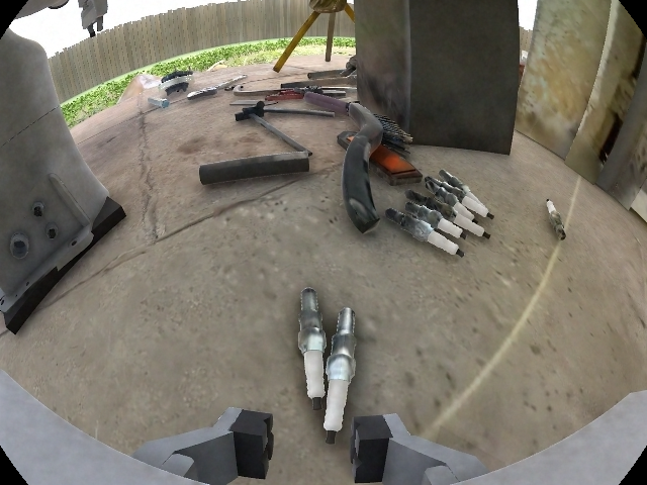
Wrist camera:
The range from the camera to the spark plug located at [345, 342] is 0.150 m.
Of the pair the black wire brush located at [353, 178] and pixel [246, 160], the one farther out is pixel [246, 160].
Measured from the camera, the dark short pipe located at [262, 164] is 0.280 m away.
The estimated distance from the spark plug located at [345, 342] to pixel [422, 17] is 0.380 m.
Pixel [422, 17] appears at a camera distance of 0.236 m.
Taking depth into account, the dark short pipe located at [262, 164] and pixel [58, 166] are 0.234 m apart.
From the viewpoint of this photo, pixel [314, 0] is 0.673 m away.
